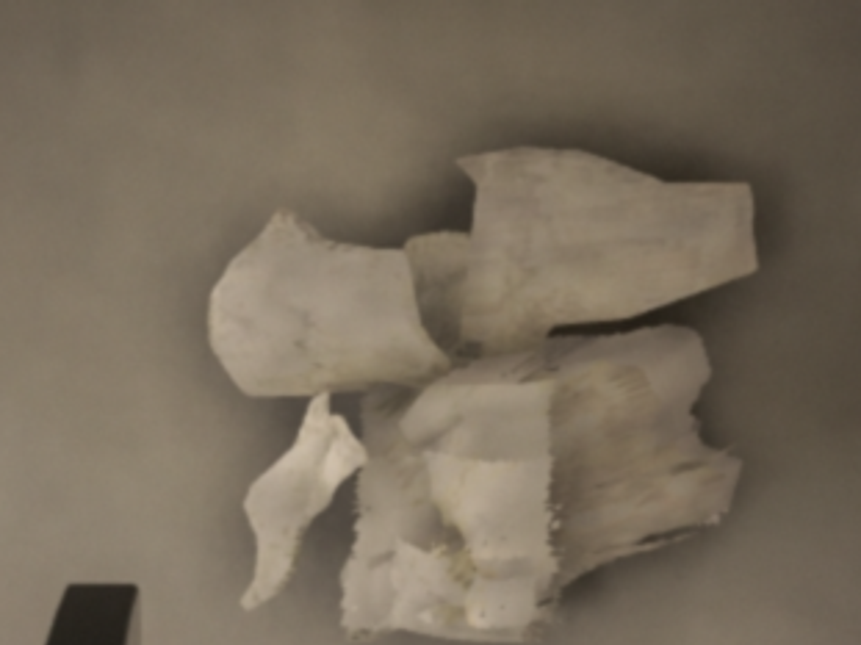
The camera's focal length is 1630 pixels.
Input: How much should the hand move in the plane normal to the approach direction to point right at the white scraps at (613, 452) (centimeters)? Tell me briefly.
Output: About 1.4 centimetres to the right and 0.4 centimetres up.
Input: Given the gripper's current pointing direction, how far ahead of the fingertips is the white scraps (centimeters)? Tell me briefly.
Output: Something like 4.6 centimetres.
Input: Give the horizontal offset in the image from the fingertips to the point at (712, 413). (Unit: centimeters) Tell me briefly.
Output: Around 2.8 centimetres to the right.
